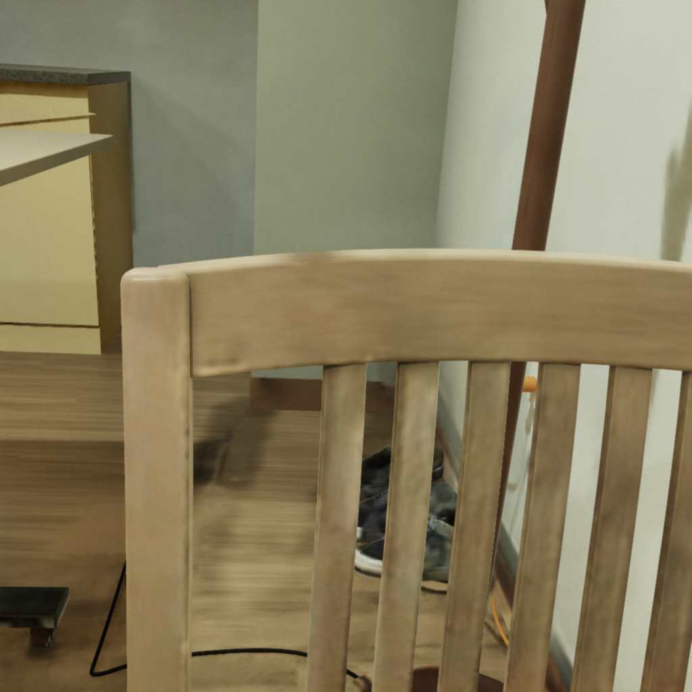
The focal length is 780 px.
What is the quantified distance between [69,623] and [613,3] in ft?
4.446

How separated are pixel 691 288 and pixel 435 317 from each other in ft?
0.509

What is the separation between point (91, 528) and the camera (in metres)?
1.692

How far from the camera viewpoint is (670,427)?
91.2cm

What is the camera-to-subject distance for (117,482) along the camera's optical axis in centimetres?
187.5

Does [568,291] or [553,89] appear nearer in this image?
[568,291]

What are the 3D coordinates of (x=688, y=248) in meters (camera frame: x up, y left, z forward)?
(0.111, -0.389, 0.883)

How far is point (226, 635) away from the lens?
140.3 centimetres

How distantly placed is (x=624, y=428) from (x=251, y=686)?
3.336 ft

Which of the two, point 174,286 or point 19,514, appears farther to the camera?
point 19,514

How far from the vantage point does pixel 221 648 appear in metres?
1.372

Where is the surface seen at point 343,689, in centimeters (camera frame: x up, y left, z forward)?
(-21.6, 0.1, 48.8)

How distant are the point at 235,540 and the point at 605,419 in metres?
1.313

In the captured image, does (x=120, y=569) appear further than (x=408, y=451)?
Yes

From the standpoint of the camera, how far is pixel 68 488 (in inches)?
72.30

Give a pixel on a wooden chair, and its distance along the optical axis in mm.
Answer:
(588,315), 464 mm

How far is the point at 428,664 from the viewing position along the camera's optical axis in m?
1.345

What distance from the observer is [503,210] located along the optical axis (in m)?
1.562
